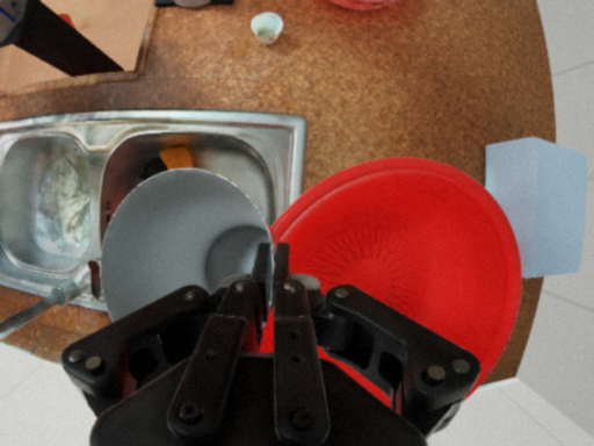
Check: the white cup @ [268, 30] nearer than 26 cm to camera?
No.
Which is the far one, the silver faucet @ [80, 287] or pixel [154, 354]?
silver faucet @ [80, 287]
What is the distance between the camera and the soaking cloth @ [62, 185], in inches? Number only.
24.5
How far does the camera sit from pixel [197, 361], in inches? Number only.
2.7
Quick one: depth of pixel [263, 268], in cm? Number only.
12.6
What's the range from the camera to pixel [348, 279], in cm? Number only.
49.5
